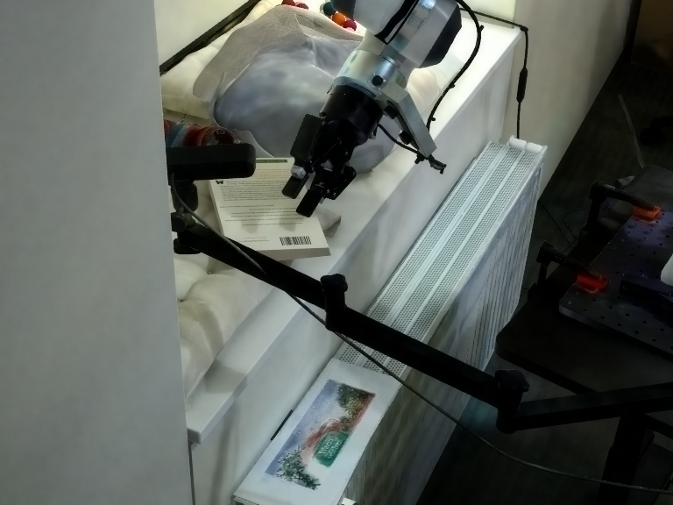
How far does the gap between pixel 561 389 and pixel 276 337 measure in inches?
46.11

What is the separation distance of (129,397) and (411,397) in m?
0.685

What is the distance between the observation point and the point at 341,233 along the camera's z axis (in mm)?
1558

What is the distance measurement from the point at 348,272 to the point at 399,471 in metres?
0.372

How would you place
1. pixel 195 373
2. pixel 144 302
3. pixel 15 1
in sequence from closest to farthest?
pixel 15 1 → pixel 144 302 → pixel 195 373

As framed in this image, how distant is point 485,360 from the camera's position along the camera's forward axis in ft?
7.224

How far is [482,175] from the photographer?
2.067 meters

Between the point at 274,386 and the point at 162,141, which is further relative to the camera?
the point at 274,386

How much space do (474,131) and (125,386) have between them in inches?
46.01

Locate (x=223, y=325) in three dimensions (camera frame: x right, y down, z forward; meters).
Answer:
(-0.141, 0.092, 1.333)

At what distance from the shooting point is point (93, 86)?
872 mm

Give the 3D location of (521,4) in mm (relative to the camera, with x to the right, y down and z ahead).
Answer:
(378, -505, 2141)

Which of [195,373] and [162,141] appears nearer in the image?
[162,141]

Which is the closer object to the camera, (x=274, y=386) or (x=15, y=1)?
(x=15, y=1)

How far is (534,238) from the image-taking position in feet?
9.271

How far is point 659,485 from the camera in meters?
2.040

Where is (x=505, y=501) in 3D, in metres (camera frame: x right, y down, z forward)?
(0.338, 0.498, 2.115)

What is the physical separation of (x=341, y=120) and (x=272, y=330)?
0.290 meters

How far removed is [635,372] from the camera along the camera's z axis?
1339mm

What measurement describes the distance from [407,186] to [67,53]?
3.252 feet

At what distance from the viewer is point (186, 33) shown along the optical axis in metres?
1.855

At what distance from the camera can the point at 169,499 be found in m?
1.253

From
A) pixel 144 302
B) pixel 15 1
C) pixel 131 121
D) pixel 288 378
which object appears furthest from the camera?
pixel 288 378
